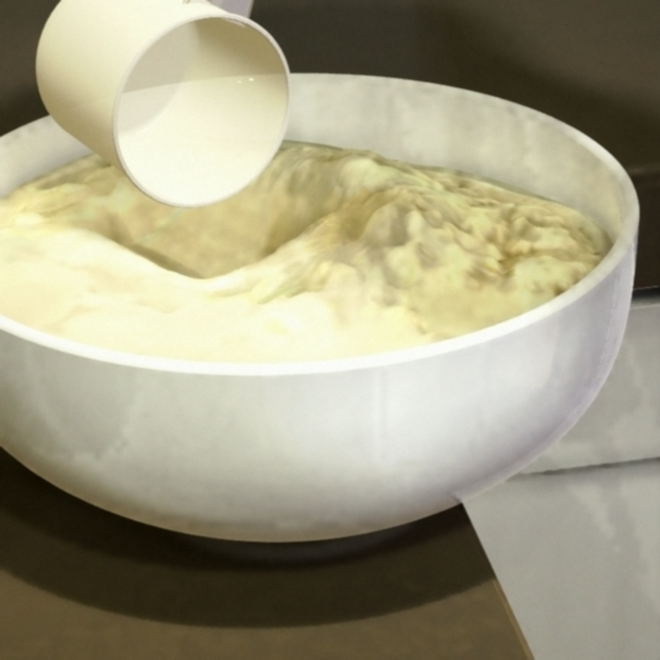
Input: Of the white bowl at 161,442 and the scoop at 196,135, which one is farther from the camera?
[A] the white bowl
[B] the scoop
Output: B
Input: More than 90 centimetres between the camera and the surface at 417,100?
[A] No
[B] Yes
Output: A
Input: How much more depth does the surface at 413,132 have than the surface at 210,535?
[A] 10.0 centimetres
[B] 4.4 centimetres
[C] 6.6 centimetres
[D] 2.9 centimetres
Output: A
